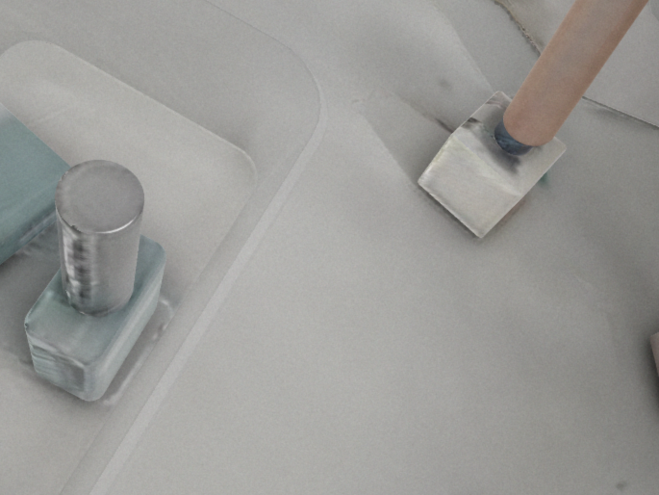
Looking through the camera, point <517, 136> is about 21.3 cm away.
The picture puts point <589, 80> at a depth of 19.1 cm.
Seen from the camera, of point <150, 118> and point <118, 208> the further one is point <150, 118>.
